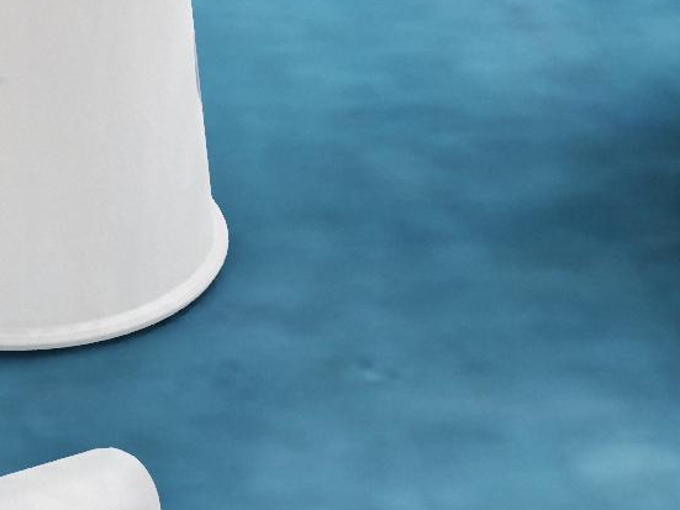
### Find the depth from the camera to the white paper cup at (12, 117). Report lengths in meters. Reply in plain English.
It's 0.847 metres away.

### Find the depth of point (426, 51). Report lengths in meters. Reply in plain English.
Close to 0.966 metres.

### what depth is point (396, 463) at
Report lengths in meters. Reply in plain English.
About 0.835 metres from the camera.

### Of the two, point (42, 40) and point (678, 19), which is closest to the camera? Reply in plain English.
Point (42, 40) is nearer the lens.

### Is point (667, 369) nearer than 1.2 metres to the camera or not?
yes

